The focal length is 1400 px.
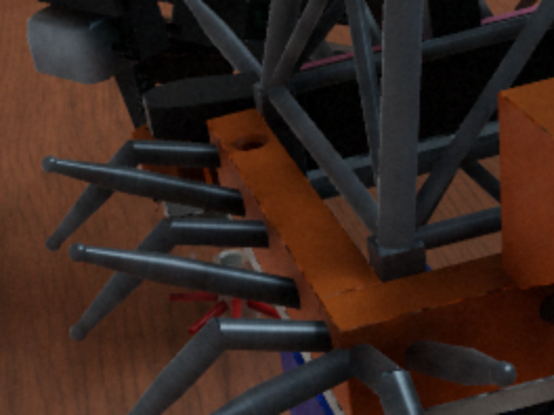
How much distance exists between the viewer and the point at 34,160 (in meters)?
0.813

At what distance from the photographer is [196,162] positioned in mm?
317

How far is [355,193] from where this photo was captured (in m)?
0.267

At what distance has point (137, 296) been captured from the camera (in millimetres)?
654

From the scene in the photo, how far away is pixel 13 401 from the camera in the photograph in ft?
1.930

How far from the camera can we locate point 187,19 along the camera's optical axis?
0.564 m

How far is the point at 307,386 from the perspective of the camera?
22.3cm

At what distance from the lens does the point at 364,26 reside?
0.263m

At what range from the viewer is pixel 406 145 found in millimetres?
244

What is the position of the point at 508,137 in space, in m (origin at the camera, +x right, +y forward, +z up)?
(0.036, 0.229, 0.011)

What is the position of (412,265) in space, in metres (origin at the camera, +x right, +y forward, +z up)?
(0.023, 0.249, -0.010)
